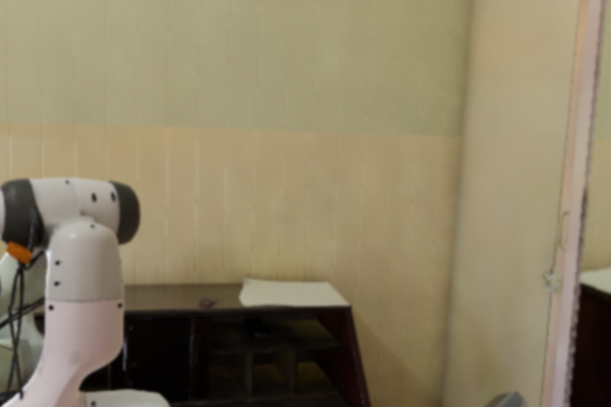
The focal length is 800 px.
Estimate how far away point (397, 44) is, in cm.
237.1
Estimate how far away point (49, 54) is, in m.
2.106
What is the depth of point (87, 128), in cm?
216.5
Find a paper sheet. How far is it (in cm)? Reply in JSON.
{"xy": [303, 295], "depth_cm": 223.2}
